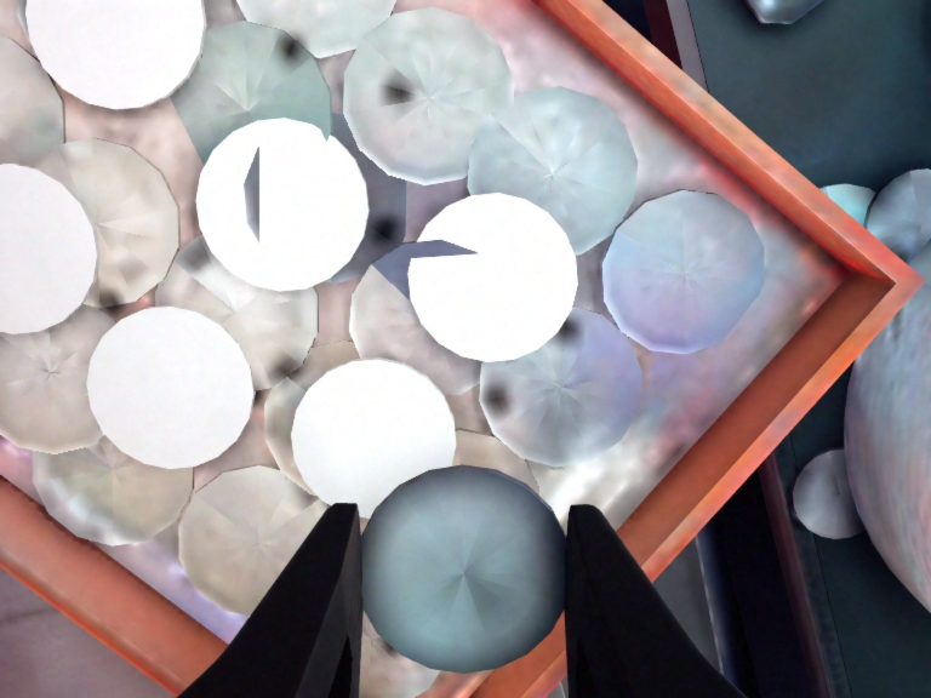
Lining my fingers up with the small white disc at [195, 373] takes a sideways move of 1.7 inches to the left.
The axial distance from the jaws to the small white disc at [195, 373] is 1.8 inches.
